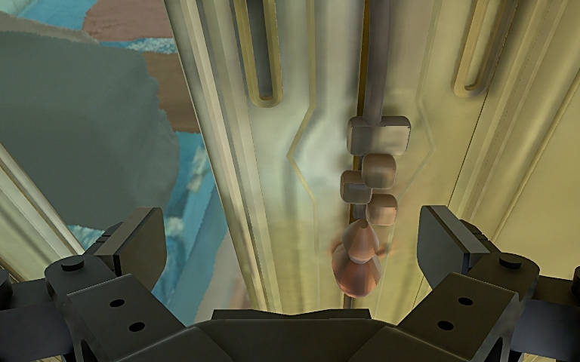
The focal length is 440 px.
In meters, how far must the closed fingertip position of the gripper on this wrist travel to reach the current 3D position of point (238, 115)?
0.112

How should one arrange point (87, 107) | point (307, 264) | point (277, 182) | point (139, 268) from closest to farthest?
point (139, 268) < point (87, 107) < point (277, 182) < point (307, 264)

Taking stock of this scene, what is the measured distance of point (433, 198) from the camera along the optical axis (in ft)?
1.020

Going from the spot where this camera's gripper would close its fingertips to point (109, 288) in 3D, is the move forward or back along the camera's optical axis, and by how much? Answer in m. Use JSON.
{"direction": "back", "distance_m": 0.070}

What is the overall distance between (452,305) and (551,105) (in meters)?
0.219

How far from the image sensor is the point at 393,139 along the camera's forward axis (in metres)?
0.238

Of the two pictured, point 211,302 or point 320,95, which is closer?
point 320,95

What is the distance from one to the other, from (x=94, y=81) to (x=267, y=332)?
190mm

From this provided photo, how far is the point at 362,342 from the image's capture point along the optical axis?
0.076 meters

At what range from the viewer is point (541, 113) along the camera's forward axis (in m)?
0.252

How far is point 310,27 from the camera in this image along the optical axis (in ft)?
0.687

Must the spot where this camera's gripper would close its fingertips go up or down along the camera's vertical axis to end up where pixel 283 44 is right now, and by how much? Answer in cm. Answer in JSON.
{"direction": "up", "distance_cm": 8.4}

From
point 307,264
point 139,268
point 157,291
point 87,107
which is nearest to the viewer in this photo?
point 139,268

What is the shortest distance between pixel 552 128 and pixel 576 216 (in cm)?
10.1

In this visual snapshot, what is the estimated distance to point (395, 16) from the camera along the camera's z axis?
206mm

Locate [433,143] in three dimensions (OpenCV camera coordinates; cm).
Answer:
(8.9, -2.3, 26.9)

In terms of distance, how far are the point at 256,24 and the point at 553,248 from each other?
30.0 centimetres

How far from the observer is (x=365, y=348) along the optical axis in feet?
0.202

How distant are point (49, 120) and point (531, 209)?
32.1 centimetres

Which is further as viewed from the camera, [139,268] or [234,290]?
[234,290]

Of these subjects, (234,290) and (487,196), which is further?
(234,290)

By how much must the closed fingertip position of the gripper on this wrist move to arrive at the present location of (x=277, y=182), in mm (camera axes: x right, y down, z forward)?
(-9, -15, 145)

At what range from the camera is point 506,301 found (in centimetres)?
7.7

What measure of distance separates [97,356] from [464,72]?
0.211 metres

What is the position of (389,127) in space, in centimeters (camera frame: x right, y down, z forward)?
(5.3, -2.8, 23.2)

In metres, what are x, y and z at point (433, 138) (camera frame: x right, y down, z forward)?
(0.087, -0.026, 0.266)

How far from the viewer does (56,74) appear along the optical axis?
222 mm
